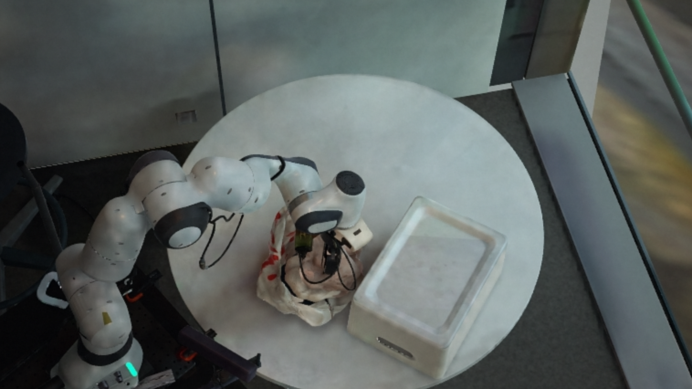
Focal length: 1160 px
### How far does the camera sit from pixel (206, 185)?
236 cm

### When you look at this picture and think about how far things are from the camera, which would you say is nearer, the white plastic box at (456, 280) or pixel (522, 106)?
the white plastic box at (456, 280)

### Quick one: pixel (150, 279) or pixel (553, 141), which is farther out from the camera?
pixel (553, 141)

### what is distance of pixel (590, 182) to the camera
408 cm

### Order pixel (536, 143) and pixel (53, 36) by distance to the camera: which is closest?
pixel (53, 36)

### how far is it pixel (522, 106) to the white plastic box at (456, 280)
154 cm

